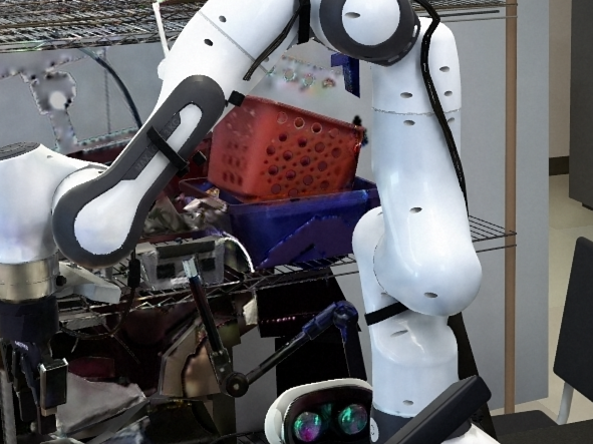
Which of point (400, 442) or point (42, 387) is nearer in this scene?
point (400, 442)

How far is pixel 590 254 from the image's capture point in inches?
115.71

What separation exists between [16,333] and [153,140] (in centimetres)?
30.2

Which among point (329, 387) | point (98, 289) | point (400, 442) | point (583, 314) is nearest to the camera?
point (400, 442)

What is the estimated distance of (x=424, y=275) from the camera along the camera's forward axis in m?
1.728

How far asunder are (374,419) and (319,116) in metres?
1.335

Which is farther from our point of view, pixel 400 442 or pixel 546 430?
pixel 546 430

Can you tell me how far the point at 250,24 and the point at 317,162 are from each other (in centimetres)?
146.9

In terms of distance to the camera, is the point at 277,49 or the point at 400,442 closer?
the point at 400,442

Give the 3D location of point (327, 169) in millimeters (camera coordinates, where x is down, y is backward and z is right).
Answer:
(-113, -3164, 67)

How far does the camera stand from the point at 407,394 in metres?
1.837

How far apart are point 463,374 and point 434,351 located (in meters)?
0.106

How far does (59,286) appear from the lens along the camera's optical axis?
175.3 cm

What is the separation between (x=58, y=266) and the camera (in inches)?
69.21

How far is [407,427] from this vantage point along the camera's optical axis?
1425 millimetres

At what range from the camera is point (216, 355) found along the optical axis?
7.070 feet

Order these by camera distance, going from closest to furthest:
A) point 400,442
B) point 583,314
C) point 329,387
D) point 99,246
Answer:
point 400,442 < point 99,246 < point 329,387 < point 583,314

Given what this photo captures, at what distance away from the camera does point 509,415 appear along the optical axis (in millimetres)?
3035

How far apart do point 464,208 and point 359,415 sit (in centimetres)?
45.9

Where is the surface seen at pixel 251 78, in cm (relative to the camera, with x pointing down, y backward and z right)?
(-16.9, -171.8, -5.3)

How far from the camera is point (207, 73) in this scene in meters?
1.679

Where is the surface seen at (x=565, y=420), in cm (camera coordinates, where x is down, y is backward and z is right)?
(41.6, -304.5, 56.3)

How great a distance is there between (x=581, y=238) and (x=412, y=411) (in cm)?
124.9
